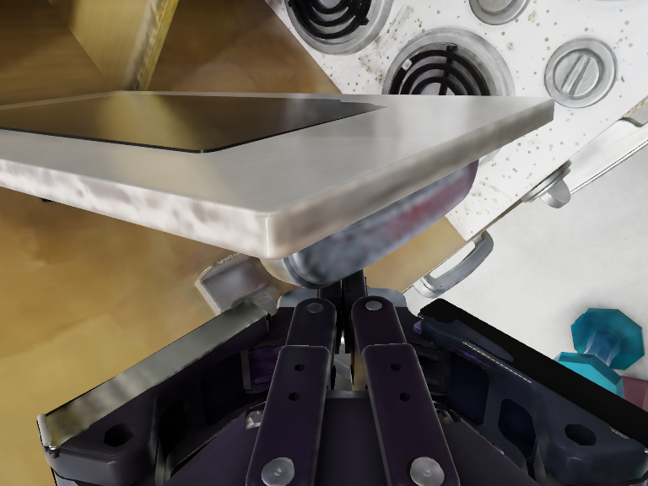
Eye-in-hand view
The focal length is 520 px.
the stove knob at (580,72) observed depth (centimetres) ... 39.4
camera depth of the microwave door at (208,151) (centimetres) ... 14.0
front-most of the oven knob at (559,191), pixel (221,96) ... pixel (221,96)
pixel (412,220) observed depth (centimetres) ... 17.4
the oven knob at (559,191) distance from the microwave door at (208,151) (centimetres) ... 44.5
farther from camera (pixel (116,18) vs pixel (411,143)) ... pixel (116,18)
